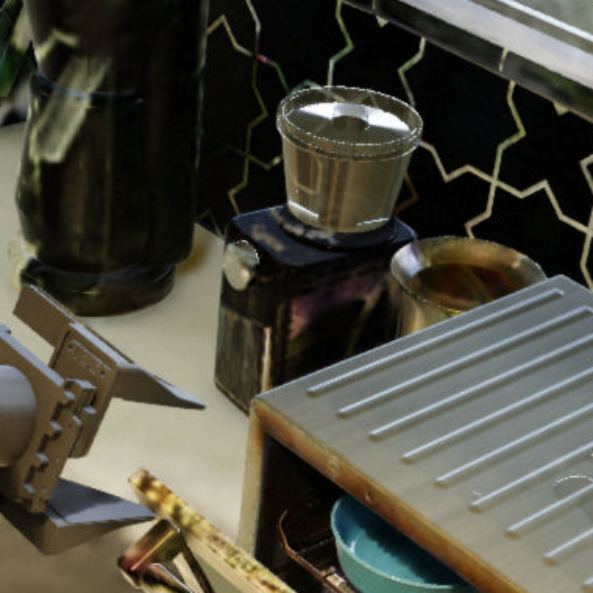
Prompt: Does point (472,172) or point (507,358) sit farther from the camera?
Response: Point (472,172).

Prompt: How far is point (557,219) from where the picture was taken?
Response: Roughly 1.36 m.

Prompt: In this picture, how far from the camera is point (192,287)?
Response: Roughly 1.63 m.

